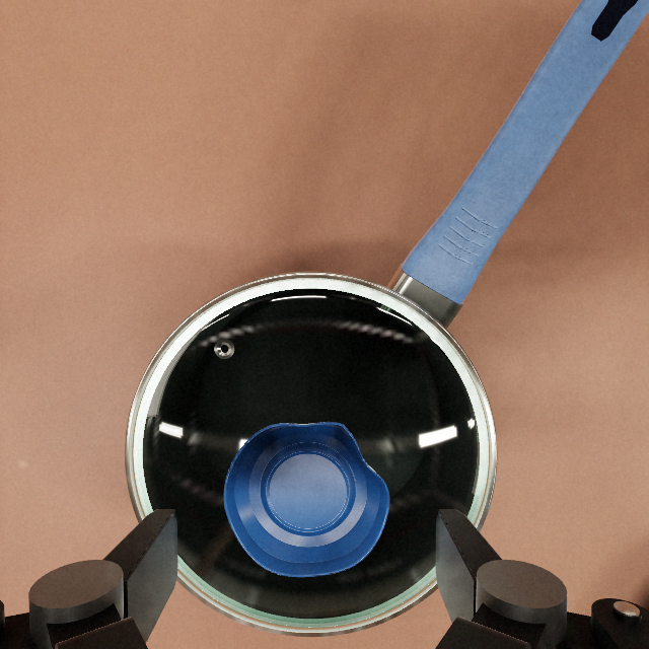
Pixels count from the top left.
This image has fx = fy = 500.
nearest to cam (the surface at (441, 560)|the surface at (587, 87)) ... the surface at (441, 560)
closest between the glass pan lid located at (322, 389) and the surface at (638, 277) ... the glass pan lid located at (322, 389)
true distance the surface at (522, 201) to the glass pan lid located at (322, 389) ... 5 inches
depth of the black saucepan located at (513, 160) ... 8 inches
